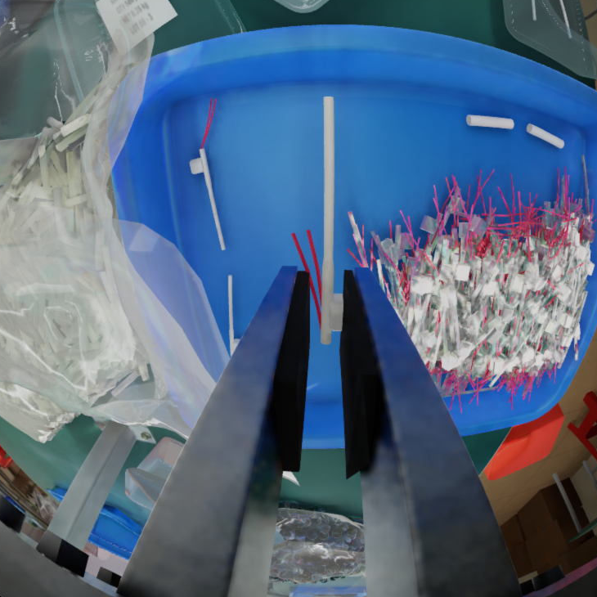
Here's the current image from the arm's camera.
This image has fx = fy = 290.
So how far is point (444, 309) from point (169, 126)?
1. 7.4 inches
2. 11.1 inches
1
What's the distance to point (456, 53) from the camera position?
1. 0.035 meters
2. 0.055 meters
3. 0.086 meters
3
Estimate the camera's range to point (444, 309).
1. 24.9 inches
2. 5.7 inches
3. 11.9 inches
2
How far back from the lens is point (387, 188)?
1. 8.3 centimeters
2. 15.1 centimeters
2
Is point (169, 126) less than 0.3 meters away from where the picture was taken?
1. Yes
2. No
1
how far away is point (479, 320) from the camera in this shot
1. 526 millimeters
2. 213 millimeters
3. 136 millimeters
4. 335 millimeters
3
